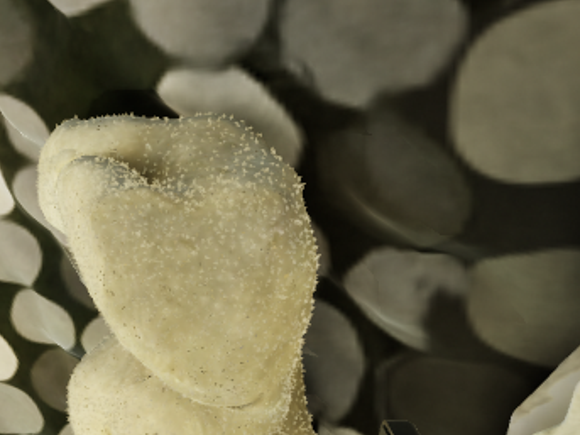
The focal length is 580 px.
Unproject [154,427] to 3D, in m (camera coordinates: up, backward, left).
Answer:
(-0.069, -0.183, 0.044)

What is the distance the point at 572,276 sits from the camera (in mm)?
191

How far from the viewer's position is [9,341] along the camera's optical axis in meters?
0.293

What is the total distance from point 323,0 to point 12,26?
0.125m

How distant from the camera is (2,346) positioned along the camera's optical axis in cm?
29.5

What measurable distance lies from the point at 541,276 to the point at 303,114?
92 mm

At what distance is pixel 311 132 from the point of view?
205mm

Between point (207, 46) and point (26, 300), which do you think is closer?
point (207, 46)

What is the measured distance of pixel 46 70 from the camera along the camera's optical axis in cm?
22.7

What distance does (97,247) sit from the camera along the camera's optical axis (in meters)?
0.165

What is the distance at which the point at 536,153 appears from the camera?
180mm

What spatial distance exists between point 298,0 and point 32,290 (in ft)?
0.625

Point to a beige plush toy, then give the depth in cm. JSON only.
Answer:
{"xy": [212, 344], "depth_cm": 16.5}

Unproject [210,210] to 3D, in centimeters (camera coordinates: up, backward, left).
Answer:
(0.2, -16.4, 2.3)

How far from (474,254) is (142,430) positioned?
12.8 cm

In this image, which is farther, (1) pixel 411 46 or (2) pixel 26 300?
(2) pixel 26 300

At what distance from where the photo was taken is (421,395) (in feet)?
0.794

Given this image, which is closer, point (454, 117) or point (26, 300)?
point (454, 117)
